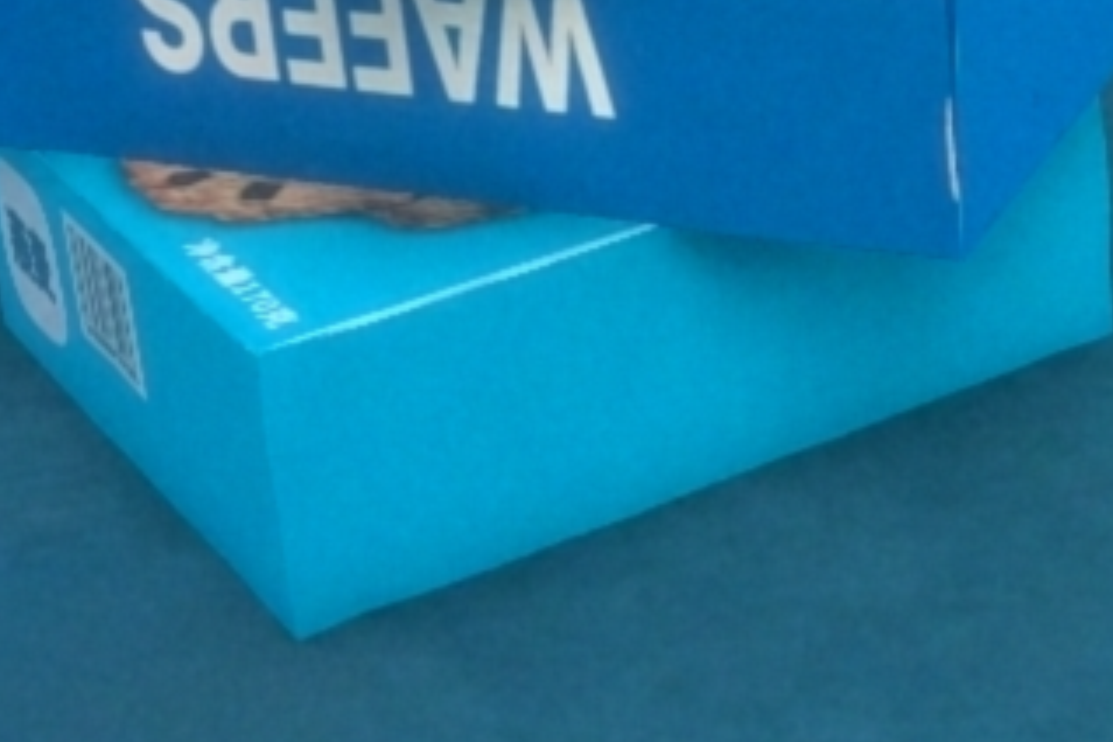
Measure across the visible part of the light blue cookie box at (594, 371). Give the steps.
Real size ≈ 17.0 cm
Endpoints: (70, 394), (1059, 351)
Size in the image = sqrt((1059 - 70)^2 + (394 - 351)^2) = 990 px
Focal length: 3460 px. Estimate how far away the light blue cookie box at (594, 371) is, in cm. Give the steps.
Depth = focal length * real size / size in the image = 3460 * 17.0 / 990 = 59.4 cm
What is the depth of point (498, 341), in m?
0.539
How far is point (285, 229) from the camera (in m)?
0.553
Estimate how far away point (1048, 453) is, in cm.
57.9
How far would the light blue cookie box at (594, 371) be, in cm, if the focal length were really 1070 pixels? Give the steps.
Depth = focal length * real size / size in the image = 1070 * 17.0 / 990 = 18.4 cm
